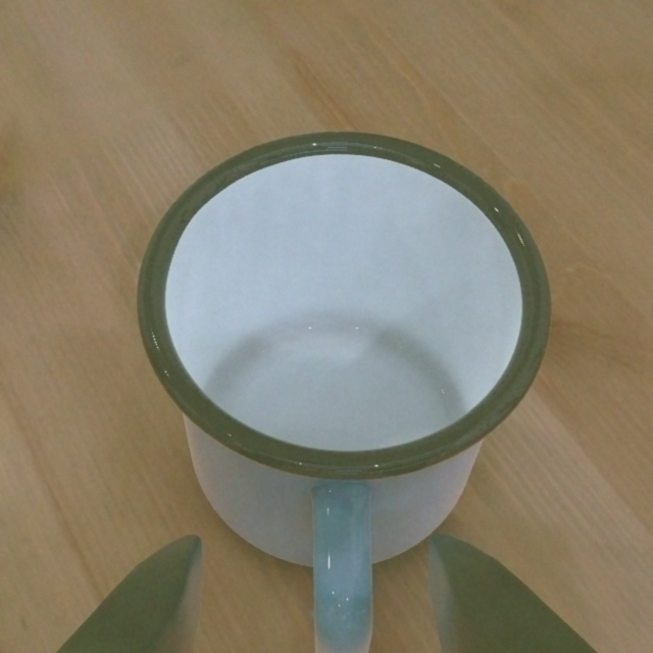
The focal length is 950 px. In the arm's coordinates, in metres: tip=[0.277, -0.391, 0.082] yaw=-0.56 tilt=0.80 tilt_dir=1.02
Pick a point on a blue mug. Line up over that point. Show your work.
Blue mug: pixel (332, 377)
Spot straight below the gripper: (304, 644)
Error right in the picture ~ 0.010 m
Error up in the picture ~ 0.078 m
Picture right, in the arm's axes = (cos(yaw), sin(yaw)) = (cos(-0.56), sin(-0.56)) = (0.847, -0.531)
Picture up, in the arm's axes = (-sin(yaw), cos(yaw)) = (0.531, 0.847)
Move = error right * picture right + error up * picture up = 0.010 * (0.847, -0.531) + 0.078 * (0.531, 0.847) = (0.050, 0.061) m
Target = tip + move = (0.277, -0.391) + (0.050, 0.061) = (0.327, -0.330) m
Distance to move = sqrt(0.050**2 + 0.061**2) = 0.079 m
Lined up before the move (within 0.02 m)? 0.079 >= 0.02, so no
